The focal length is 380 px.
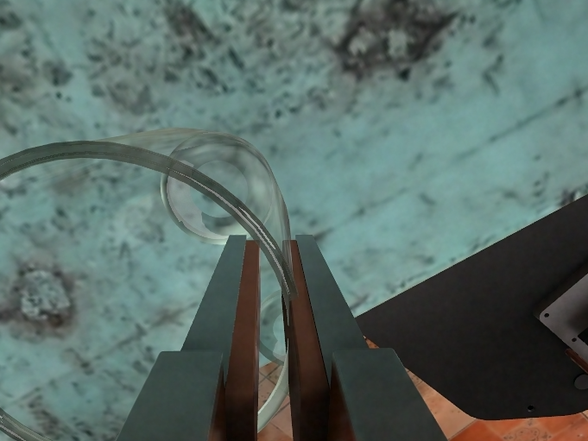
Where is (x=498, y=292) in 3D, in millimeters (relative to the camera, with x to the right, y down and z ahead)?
(279, 99, 525)

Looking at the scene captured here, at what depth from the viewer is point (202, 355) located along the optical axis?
36 mm

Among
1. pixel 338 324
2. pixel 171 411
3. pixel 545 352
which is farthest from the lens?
pixel 545 352

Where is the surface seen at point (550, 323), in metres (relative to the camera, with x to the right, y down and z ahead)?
(0.348, 0.140, 0.525)

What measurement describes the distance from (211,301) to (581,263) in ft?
1.996

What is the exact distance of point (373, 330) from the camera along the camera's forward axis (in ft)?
1.764

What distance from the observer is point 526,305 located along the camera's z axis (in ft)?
1.748

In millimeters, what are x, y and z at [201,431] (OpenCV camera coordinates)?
(-7, 16, 27)

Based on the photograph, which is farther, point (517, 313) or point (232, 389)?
point (517, 313)

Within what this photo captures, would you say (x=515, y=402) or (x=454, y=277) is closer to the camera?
(x=454, y=277)

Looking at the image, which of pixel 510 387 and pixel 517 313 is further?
pixel 510 387

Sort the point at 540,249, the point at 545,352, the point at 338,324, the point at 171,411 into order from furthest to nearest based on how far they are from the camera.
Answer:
the point at 545,352
the point at 540,249
the point at 338,324
the point at 171,411

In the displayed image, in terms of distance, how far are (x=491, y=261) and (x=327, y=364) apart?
0.537 metres

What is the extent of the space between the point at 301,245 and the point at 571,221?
1.803 feet

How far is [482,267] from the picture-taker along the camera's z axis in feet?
1.684

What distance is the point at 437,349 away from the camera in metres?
0.550

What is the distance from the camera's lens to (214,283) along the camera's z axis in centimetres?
6.1

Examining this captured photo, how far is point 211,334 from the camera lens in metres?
0.047

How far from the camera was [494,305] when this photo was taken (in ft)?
1.743

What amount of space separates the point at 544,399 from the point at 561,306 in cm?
16.8

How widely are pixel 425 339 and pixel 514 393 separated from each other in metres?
0.173

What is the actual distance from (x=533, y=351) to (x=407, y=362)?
0.593 feet

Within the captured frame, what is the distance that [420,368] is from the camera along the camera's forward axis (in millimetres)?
559
